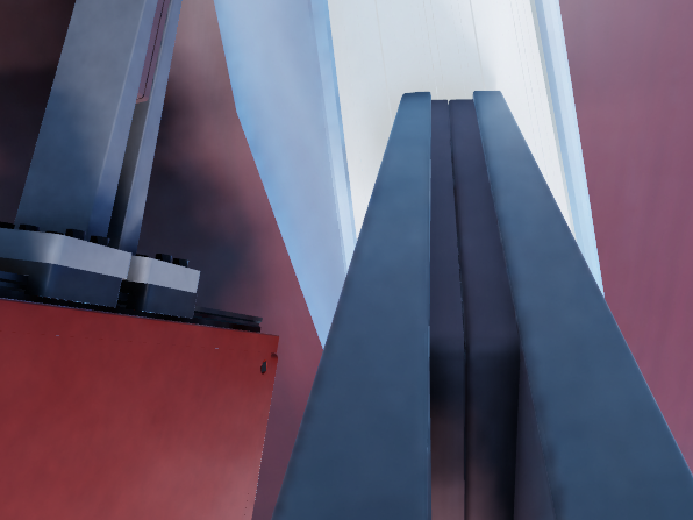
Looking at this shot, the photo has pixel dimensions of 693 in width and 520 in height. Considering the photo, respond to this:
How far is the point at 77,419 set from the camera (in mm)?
168

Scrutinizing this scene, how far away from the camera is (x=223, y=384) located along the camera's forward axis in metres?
0.225

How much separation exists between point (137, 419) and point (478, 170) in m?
0.142

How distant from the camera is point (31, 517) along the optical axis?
0.159 metres

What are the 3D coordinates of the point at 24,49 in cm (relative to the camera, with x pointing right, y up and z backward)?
(-9.9, 6.6, -24.1)

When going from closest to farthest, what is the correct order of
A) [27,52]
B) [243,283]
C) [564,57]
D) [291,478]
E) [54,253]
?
[291,478] → [564,57] → [54,253] → [27,52] → [243,283]

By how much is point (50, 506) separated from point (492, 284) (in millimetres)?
142

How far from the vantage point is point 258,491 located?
15.61 inches

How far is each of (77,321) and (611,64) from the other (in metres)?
0.194

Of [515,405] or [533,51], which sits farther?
[533,51]

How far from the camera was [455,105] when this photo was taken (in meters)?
0.087

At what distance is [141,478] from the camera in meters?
0.192

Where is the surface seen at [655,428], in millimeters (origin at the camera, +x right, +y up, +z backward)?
(14, -8, -35)

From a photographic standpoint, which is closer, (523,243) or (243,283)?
(523,243)

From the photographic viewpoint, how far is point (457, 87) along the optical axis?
9.2 cm

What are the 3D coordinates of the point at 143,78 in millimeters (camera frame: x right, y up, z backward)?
(-50, 46, -192)

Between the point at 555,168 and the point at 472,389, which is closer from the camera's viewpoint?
the point at 472,389

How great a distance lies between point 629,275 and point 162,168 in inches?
7.84

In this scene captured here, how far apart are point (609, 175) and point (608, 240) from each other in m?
0.034

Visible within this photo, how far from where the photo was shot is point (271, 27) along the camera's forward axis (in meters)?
0.112

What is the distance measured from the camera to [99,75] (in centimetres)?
18.8

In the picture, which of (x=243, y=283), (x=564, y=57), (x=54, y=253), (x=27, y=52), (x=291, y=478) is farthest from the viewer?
(x=243, y=283)
